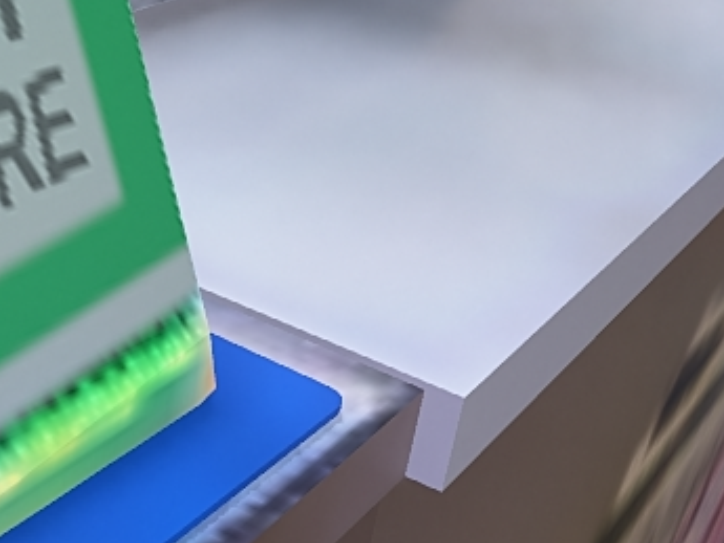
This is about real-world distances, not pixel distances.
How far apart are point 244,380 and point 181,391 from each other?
0.83 inches

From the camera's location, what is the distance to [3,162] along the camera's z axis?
10.39 inches

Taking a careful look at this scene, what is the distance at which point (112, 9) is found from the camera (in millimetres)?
290

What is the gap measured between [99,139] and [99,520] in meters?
0.07

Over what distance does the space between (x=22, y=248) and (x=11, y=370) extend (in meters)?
0.02

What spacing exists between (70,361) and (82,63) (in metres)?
0.05

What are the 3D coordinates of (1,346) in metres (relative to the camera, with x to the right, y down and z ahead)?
(-0.055, 0.011, 0.255)

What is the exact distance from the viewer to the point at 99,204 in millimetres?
277

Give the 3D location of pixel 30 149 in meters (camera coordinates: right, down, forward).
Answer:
(-0.053, -0.020, 0.269)

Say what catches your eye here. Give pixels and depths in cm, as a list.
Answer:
- blue flat slab [269,401]: 30.1 cm

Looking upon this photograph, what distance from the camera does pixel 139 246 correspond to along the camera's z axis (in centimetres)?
28.1

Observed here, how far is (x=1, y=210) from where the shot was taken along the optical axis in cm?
26.1

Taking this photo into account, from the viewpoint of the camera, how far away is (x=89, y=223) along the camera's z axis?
0.27 metres

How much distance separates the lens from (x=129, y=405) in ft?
0.89

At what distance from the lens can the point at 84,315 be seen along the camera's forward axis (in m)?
0.27
